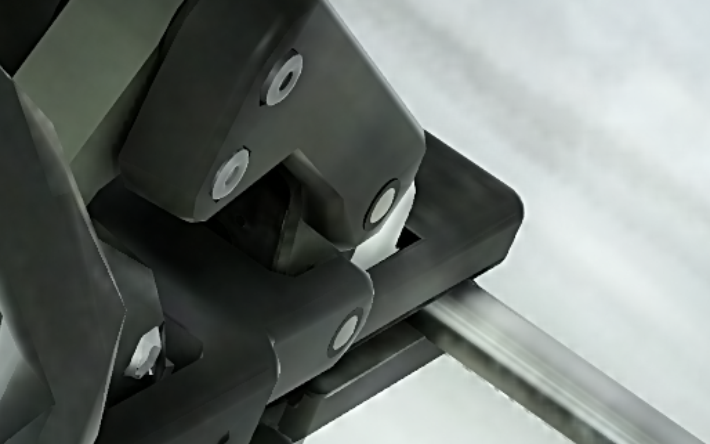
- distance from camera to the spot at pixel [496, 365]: 55.0 centimeters
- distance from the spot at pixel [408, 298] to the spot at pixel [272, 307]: 3.5 centimeters
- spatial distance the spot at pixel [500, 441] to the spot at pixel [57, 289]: 56.3 centimeters
